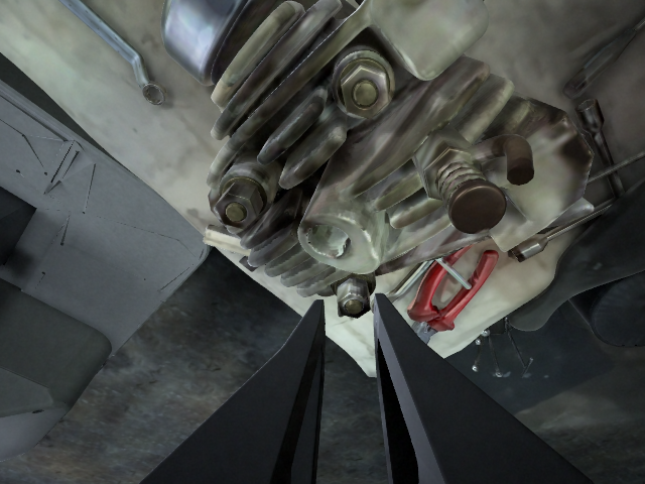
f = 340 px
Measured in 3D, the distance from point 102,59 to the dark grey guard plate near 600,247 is 18.8 inches.
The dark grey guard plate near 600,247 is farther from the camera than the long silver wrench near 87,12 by 2.3 inches.
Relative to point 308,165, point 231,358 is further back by 34.6 inches.
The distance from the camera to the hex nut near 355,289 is 4.6 inches.
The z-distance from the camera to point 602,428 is 42.3 inches.
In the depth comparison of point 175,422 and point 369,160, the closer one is point 369,160.
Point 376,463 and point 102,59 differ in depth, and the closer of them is point 102,59.
